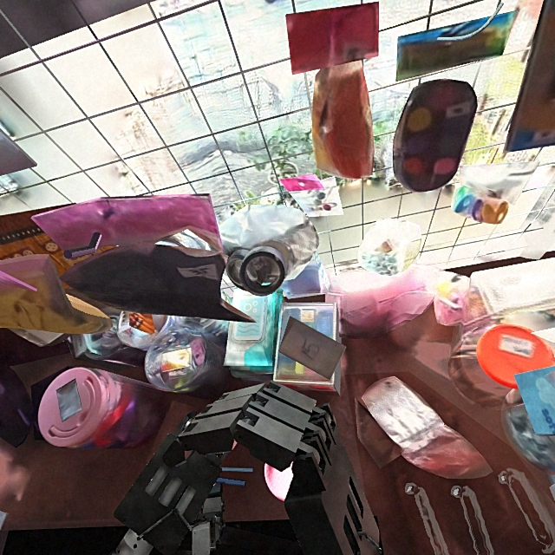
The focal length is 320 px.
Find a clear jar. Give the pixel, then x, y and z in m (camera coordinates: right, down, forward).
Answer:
(466,368), at (0.294, 0.142, 0.491)

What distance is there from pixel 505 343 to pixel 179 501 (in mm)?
533

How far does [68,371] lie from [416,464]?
616mm

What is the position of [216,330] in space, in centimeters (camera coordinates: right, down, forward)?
(-11.7, 10.2, 60.3)

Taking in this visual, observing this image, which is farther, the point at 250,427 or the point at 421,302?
the point at 421,302

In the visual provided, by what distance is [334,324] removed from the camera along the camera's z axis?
0.56 meters

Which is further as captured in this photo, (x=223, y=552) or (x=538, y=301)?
(x=223, y=552)

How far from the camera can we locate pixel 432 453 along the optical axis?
0.52m

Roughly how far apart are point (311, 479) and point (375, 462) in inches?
14.00

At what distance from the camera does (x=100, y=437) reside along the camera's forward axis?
52.8 cm

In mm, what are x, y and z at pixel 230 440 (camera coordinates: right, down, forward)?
(-41, 142, 276)

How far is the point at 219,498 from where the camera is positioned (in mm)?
547

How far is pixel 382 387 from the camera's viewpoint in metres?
0.59

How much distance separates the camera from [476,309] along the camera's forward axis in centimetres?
53.7

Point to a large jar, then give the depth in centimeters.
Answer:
(141, 405), 60.6 centimeters

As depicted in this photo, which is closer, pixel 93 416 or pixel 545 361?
pixel 545 361

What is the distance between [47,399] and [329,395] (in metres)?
0.50

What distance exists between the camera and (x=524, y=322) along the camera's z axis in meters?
0.51

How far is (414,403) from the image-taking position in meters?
0.57

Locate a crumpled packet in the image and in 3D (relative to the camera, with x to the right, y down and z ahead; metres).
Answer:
(456, 453), at (0.293, 0.289, 0.516)
